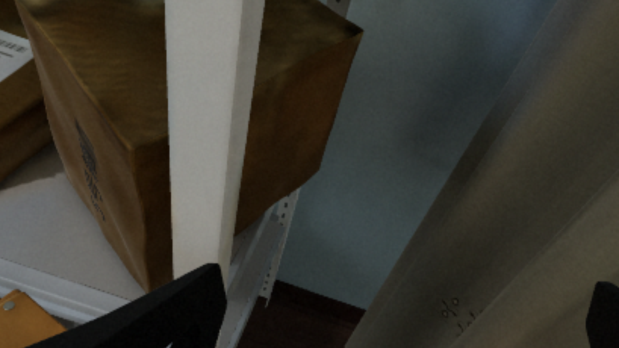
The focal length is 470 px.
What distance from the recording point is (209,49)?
0.800ft

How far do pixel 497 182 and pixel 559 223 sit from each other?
8.8 cm

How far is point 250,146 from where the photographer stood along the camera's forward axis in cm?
50.2

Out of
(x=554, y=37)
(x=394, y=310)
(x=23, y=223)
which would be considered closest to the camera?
(x=554, y=37)

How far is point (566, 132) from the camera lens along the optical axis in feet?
1.492

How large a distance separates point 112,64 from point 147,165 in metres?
0.098

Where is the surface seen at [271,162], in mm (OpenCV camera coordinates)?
(-42, -13, 567)

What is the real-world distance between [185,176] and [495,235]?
0.418 metres

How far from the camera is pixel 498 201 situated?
560 mm

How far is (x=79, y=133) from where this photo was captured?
1.581 ft

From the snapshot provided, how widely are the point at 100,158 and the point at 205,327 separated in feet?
1.241

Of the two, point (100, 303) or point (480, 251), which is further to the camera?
point (480, 251)

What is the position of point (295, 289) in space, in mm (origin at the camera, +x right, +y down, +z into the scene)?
(-32, 332, 1379)

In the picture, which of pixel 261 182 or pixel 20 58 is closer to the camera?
pixel 261 182

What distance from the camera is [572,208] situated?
0.478 meters

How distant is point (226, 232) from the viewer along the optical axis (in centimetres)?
37.8

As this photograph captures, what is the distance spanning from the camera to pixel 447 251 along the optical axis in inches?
26.48

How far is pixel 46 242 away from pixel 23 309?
0.939 feet

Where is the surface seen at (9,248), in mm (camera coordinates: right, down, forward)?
(-322, 82, 569)

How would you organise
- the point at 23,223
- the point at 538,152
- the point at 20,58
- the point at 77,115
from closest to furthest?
the point at 77,115, the point at 538,152, the point at 23,223, the point at 20,58

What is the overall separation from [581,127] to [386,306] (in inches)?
21.51

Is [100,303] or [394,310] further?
[394,310]

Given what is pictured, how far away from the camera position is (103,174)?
1.542 ft
